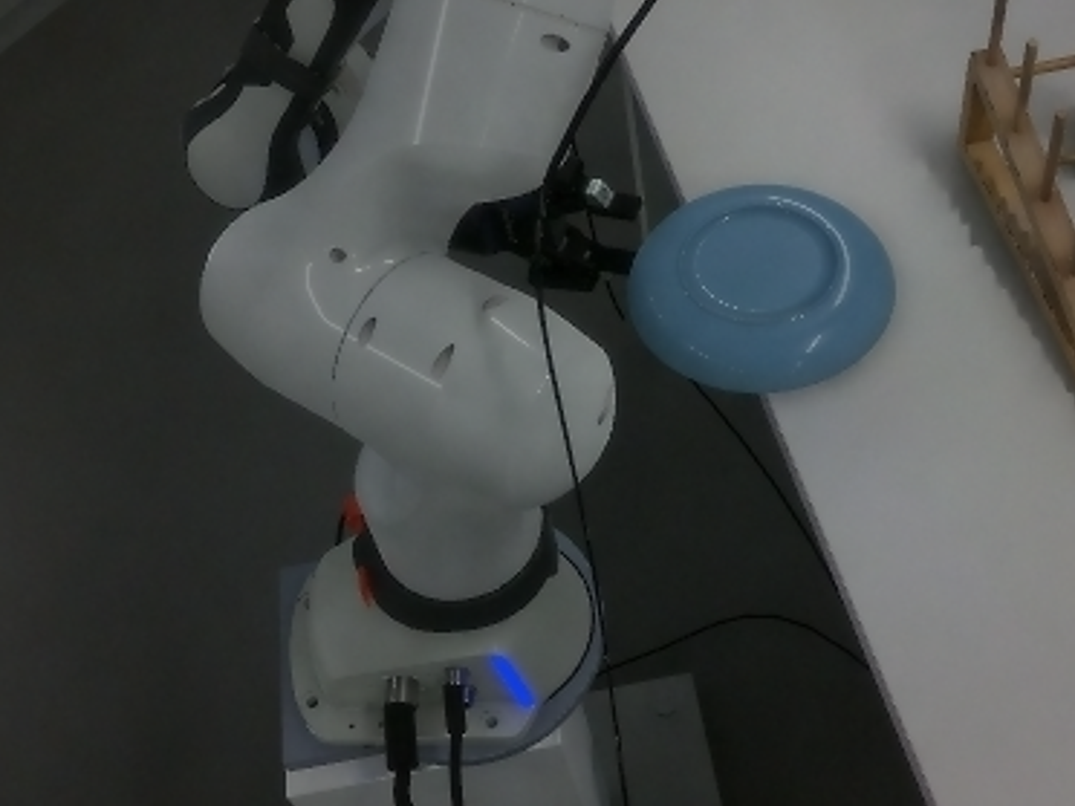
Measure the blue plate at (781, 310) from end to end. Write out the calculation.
Physical size ≈ 19.5 cm
Endpoints: (627, 288), (895, 288)
Size in pixels = 895 - 627 = 268 px
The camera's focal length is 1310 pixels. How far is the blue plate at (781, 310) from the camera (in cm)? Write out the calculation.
Depth = focal length × physical size / size in pixels = 1310 × 19.5 / 268 = 95.3 cm
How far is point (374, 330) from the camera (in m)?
0.667
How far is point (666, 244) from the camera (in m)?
0.992
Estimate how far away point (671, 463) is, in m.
1.797
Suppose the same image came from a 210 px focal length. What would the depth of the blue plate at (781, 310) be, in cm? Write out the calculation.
Depth = focal length × physical size / size in pixels = 210 × 19.5 / 268 = 15.3 cm
